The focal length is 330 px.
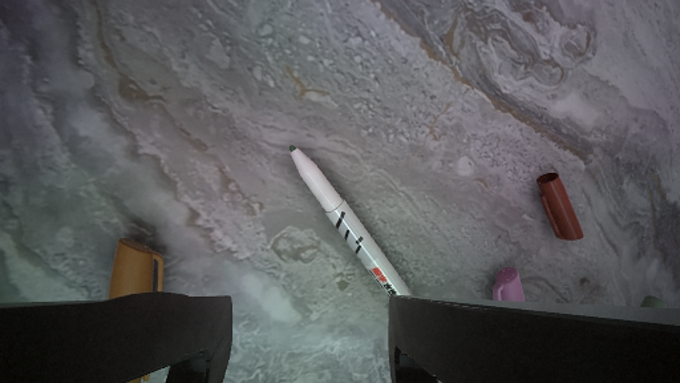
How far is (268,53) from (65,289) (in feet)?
0.380

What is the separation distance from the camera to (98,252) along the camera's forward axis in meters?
0.121

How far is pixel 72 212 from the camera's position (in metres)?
0.117

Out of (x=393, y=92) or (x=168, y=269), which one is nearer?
(x=168, y=269)

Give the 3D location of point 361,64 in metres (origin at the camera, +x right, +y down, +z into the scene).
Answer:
(0.010, -0.056, 0.144)

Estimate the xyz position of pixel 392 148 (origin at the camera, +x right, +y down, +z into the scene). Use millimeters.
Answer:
(25, -20, 153)

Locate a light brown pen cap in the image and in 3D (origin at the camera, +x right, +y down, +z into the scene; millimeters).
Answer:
(140,266), at (-70, 26, 114)

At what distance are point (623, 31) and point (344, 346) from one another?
236 mm

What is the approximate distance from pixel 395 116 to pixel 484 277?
0.334 feet

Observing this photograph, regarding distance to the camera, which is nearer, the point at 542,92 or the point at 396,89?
the point at 396,89

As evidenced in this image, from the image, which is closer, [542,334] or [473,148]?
[542,334]

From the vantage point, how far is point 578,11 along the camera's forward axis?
0.178 metres

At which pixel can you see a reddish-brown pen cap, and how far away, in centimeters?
(554,192), 17.3 centimeters

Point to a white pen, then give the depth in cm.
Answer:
(360, 248), 14.2 cm

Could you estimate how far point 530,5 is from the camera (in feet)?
0.551

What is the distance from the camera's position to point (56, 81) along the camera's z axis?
111mm

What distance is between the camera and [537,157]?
0.181 meters

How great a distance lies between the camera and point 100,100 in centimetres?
11.5

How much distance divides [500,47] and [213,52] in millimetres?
137

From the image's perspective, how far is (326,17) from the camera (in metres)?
0.136
